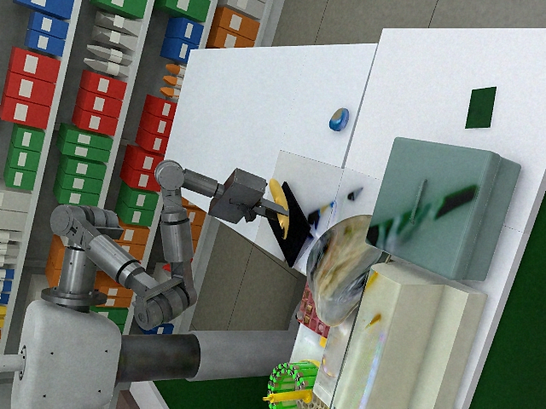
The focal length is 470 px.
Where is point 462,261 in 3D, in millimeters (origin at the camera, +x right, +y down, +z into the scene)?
(317, 95, 788)

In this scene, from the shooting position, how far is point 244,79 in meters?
1.683

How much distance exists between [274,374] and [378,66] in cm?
79.6

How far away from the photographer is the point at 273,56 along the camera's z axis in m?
1.548

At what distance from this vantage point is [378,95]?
113.6cm

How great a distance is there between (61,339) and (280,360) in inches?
29.75

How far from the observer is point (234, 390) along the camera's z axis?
2124mm

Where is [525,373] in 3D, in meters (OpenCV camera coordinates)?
(0.541, 0.362, 1.009)

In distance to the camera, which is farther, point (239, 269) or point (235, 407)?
point (239, 269)

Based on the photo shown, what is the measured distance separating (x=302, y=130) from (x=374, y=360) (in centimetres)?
74.3

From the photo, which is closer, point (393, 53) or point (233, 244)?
point (393, 53)

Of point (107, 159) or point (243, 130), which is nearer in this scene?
point (243, 130)

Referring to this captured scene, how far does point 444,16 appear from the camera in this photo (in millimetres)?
2005

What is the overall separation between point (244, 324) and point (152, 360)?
4.915 ft

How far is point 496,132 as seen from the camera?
877 millimetres

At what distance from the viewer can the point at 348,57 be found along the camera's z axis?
4.085ft

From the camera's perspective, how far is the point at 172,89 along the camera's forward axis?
2869 mm
